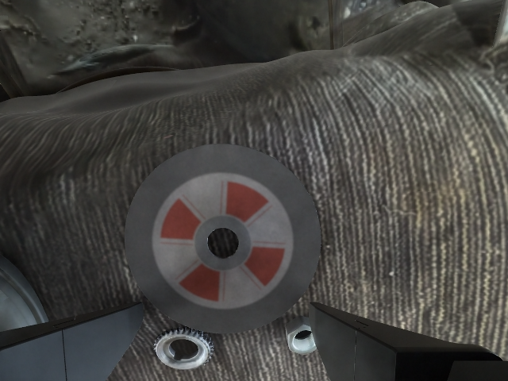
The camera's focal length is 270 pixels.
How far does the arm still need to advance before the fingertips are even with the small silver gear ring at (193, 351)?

The small silver gear ring at (193, 351): 1.2 centimetres.

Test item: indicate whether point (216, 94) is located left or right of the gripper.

Left for point (216, 94).

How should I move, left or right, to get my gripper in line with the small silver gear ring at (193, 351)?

Confirmed: left.

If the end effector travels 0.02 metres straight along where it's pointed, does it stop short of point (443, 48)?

Yes

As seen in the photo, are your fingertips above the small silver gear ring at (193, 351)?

Yes.

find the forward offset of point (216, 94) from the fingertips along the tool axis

Approx. 6.1 centimetres.

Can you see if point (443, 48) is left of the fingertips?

No

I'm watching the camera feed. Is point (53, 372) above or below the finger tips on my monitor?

Point (53, 372) appears below the finger tips in the picture.

